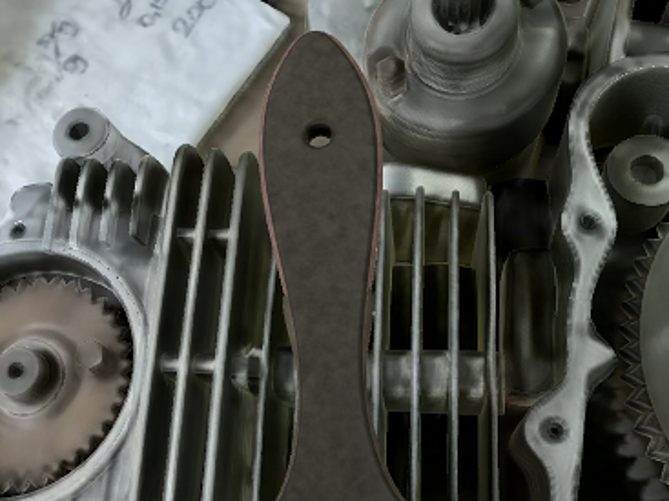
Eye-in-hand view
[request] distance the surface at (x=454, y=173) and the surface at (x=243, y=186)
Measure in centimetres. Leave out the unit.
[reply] 6.9
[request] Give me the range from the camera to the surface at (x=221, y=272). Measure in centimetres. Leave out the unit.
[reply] 23.0
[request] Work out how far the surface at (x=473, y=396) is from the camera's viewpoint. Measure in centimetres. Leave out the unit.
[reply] 19.7
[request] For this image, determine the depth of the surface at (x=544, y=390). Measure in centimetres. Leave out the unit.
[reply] 19.8
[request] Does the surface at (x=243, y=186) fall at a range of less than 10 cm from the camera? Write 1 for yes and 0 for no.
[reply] 0
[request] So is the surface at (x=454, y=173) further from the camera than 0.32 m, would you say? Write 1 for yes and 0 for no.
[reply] 0
